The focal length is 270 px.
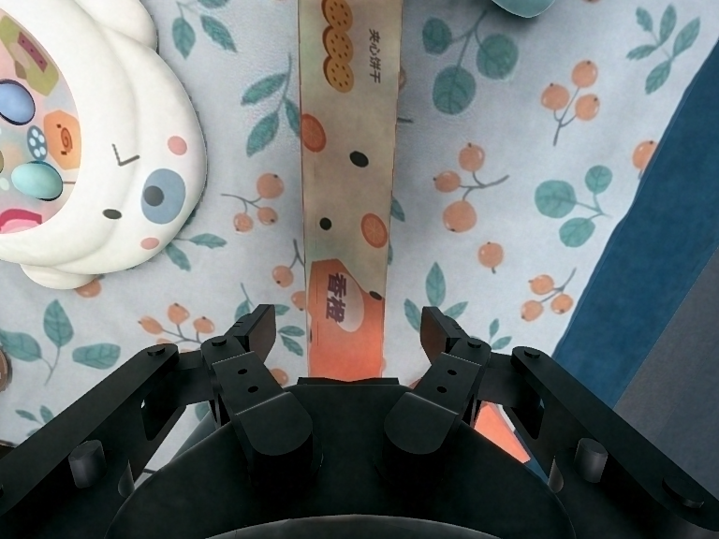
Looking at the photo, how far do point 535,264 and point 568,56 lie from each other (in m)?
0.16

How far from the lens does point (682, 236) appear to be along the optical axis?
250 mm

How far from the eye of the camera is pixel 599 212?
0.24 m

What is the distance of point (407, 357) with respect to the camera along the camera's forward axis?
0.27m

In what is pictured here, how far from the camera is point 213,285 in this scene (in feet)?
0.80

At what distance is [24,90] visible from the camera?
16.2 centimetres

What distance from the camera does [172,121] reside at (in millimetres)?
188

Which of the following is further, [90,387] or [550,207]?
[90,387]

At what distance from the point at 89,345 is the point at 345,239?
279 mm

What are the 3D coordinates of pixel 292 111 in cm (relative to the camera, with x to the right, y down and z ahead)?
(-5.2, -12.3, 21.2)

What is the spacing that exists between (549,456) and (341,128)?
155mm

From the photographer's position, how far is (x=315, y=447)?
0.06 metres

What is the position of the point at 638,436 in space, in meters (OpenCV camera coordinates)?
(0.065, 0.039, 0.063)

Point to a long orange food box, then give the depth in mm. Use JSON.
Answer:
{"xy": [339, 61], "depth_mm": 133}

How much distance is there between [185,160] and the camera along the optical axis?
0.649ft

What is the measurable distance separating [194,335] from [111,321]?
2.87 inches

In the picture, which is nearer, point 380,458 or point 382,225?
point 380,458

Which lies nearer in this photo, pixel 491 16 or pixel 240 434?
pixel 240 434
